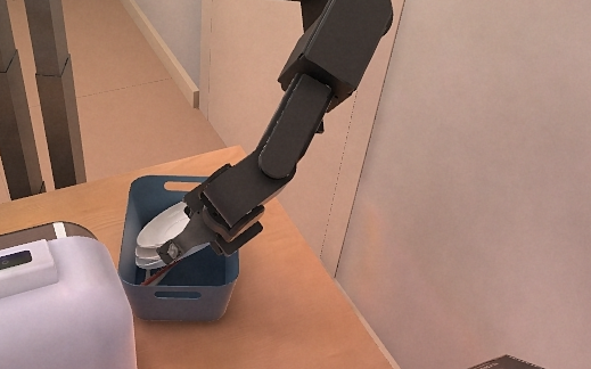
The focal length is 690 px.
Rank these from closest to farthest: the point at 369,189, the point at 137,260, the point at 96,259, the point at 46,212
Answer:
the point at 96,259 → the point at 137,260 → the point at 46,212 → the point at 369,189

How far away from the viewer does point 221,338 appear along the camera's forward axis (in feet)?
3.49

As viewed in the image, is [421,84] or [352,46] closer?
[352,46]

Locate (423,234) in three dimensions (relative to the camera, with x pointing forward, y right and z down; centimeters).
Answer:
(159.3, 29.5, 11.5)

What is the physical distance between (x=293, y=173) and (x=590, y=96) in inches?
21.26

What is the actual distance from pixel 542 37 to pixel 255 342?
0.68 meters

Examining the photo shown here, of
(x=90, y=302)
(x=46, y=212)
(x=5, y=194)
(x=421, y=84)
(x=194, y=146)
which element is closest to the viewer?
(x=90, y=302)

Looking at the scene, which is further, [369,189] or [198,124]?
[198,124]

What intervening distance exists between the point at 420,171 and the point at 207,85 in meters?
1.22

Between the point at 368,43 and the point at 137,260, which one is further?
the point at 137,260

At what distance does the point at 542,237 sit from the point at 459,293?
0.32m

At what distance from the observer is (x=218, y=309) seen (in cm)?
105.5

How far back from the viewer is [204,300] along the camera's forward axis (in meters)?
1.03

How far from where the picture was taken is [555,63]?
3.736 ft

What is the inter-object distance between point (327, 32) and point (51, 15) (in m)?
0.51

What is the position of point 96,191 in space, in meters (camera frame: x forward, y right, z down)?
(1.260, -0.369, 0.014)

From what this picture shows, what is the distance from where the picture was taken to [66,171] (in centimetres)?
135.0

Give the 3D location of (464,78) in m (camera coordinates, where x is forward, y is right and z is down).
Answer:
(1.337, 0.325, -0.205)

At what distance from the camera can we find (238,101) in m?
2.33

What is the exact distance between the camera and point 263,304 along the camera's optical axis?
1.12 m

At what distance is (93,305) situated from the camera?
2.459 ft

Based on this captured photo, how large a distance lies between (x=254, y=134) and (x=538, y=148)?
47.81 inches

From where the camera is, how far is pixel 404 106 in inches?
60.09
